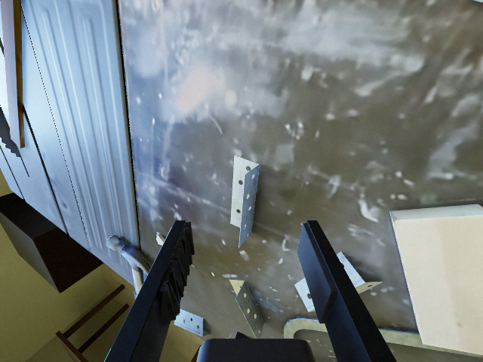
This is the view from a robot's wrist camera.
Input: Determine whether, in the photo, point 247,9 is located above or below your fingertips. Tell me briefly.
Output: Point 247,9 appears above the fingertips in the photo.
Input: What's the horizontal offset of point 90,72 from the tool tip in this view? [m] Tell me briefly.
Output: About 0.217 metres left.
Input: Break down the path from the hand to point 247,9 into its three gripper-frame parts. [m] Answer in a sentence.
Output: Head 0.002 metres right, 0.143 metres up and 0.110 metres forward.
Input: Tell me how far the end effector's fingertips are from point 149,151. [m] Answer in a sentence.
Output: The fingertips are 0.218 metres from point 149,151.
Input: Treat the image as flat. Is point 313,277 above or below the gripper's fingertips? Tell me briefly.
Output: In the image, point 313,277 is below the gripper's fingertips.
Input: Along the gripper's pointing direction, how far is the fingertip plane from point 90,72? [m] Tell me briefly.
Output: About 0.219 metres, forward only.
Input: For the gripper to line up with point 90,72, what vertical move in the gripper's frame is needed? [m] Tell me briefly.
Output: Approximately 0.099 metres up.
